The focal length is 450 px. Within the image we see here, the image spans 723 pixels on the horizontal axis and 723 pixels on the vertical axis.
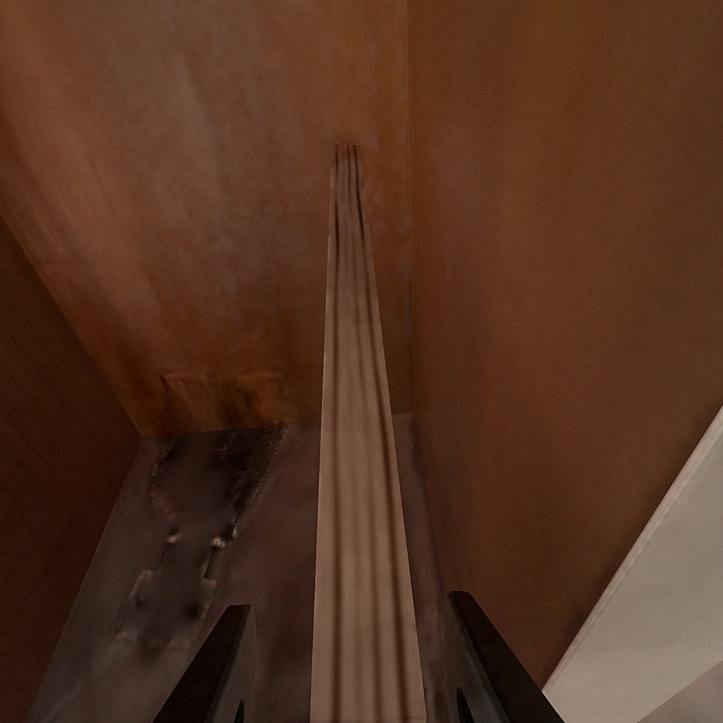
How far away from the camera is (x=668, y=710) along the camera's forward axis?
0.414 ft

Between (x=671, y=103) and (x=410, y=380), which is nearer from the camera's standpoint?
(x=671, y=103)

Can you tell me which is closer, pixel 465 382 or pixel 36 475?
pixel 465 382

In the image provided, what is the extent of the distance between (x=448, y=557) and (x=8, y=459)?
0.297 metres

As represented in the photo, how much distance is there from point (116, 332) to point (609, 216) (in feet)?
1.318

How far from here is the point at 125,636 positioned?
0.330 m

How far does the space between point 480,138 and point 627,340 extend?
0.281 ft

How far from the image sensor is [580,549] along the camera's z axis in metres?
0.084

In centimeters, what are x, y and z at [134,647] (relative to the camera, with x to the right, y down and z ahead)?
(-16.3, 20.4, 32.5)

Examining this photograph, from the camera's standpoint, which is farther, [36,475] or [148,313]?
[148,313]

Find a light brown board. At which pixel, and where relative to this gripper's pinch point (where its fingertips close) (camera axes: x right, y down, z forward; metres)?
[383, 673], offset (0.006, -0.005, -0.025)

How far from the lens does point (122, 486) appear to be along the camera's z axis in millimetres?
430

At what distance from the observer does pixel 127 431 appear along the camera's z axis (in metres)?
0.447

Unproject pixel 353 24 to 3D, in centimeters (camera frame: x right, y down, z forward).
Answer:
(-0.4, -18.8, 25.3)

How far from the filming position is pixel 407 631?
72 millimetres

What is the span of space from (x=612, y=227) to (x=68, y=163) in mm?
340

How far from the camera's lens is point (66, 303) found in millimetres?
363

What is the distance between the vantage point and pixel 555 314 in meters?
0.086
